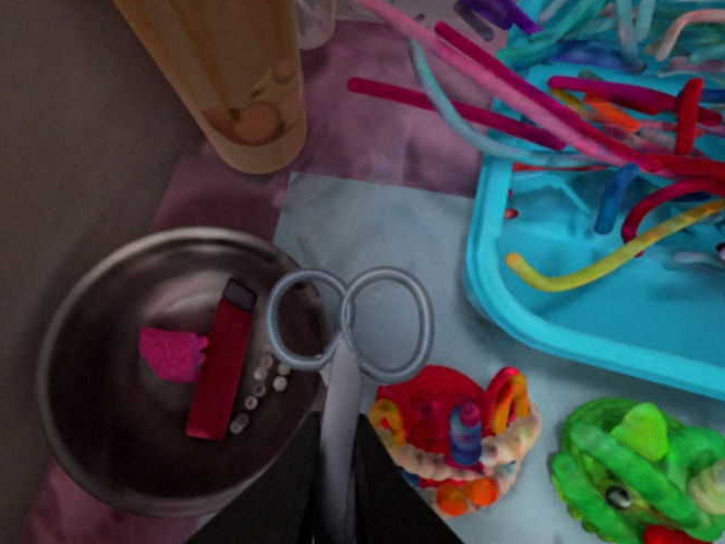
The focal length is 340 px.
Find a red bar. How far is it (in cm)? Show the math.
Position in the image: (208, 419)
Edges: (204, 437), (242, 284)
Apparent span = √((242 - 204)² + (437 - 284)²) = 158 px
Actual span ≈ 8.9 cm
Distance = focal length × actual span / apparent span = 340 × 8.9 / 158 = 19.2 cm
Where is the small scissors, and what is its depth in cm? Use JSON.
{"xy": [335, 530], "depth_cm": 8.4}
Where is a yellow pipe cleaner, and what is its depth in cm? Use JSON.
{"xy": [595, 274], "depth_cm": 16.4}
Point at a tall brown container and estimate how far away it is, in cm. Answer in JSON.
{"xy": [253, 129], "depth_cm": 19.1}
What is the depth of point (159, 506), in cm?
15.9
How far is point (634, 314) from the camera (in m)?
0.212
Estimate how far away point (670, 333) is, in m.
0.208
